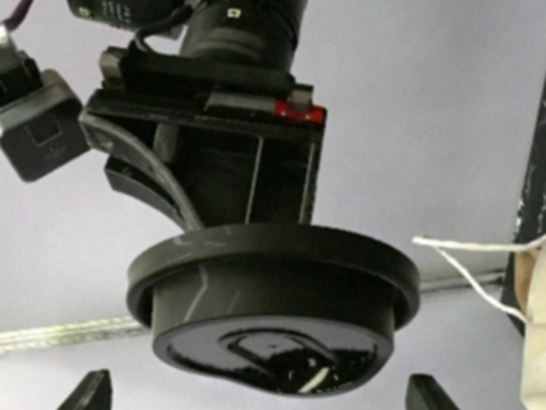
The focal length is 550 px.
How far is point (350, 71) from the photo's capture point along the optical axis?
0.790 metres

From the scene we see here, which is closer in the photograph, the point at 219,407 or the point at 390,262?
the point at 390,262

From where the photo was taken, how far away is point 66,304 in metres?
0.961

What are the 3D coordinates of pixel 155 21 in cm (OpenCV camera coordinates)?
(-6.2, -9.7, 28.8)

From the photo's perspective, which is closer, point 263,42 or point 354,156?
point 263,42

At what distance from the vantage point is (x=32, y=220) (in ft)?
2.824

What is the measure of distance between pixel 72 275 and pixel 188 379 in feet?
0.851

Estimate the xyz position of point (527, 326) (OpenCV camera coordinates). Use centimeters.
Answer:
(17.7, 8.4, 38.5)

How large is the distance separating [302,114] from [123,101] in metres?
0.075

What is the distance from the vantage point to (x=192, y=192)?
228mm

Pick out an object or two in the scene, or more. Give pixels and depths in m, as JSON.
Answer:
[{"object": "black cup lid", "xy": [296, 325], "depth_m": 0.147}]

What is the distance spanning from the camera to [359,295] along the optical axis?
0.144 metres

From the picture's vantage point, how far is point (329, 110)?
2.690ft

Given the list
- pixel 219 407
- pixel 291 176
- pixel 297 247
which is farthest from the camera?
pixel 219 407

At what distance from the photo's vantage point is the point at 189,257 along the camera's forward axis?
0.450 ft

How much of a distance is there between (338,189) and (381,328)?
0.758 m

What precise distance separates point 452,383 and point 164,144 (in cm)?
78.1

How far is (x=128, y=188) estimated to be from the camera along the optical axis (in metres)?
0.264
